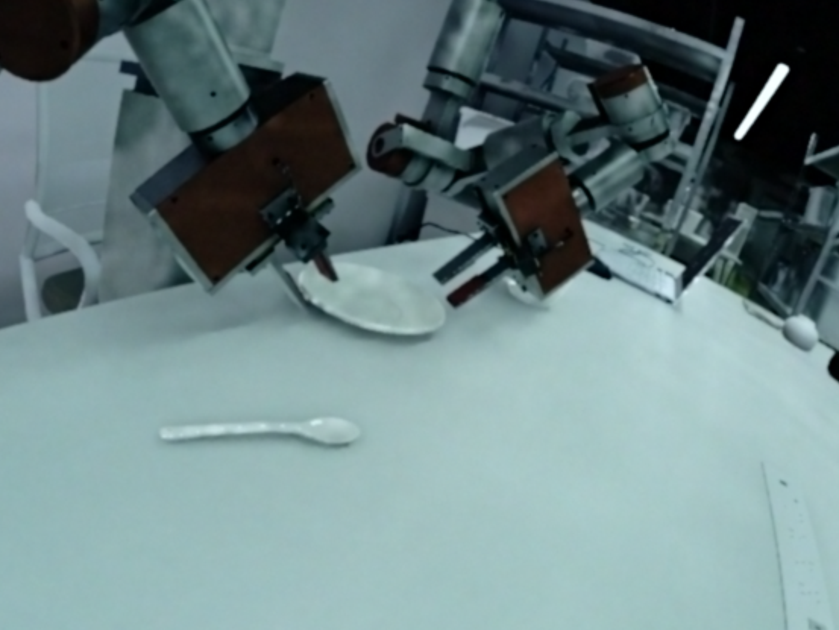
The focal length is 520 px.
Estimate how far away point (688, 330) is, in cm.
90.2
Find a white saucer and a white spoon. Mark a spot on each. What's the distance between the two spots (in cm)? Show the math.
White saucer: pixel (416, 313), depth ≈ 52.4 cm
White spoon: pixel (333, 428), depth ≈ 32.8 cm
Gap across the image ≈ 10.4 cm
Depth gap = 52.4 - 32.8 = 19.6 cm
Total distance = √(gap across the image² + depth gap²) = √(10.4² + 19.6²) = 22.2 cm
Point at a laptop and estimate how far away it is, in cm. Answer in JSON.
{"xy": [665, 292], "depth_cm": 106.9}
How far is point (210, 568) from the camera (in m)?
0.211
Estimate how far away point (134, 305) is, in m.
0.390
